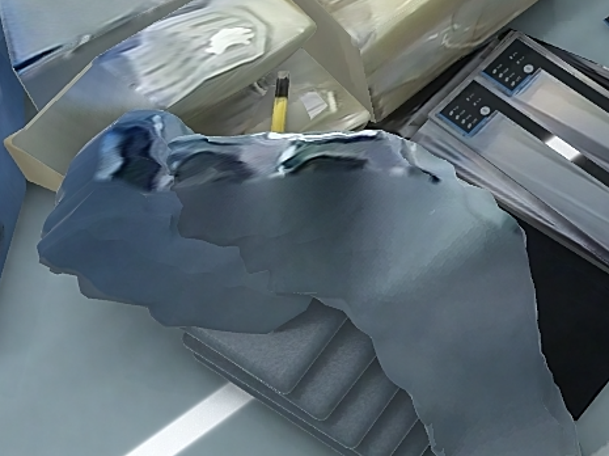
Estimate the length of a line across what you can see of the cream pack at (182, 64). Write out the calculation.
Actual size ≈ 24.9 cm
Edges: (29, 155), (291, 1)
Apparent size = √((291 − 29)² + (155 − 1)²) = 304 px
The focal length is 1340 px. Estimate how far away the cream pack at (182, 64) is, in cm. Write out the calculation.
Depth = focal length × actual size ÷ apparent size = 1340 × 24.9 ÷ 304 = 109.8 cm
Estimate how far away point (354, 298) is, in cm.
95.4
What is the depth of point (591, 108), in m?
1.07
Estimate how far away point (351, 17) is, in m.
1.06
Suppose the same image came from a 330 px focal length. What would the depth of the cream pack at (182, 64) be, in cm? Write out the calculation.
Depth = focal length × actual size ÷ apparent size = 330 × 24.9 ÷ 304 = 27.0 cm
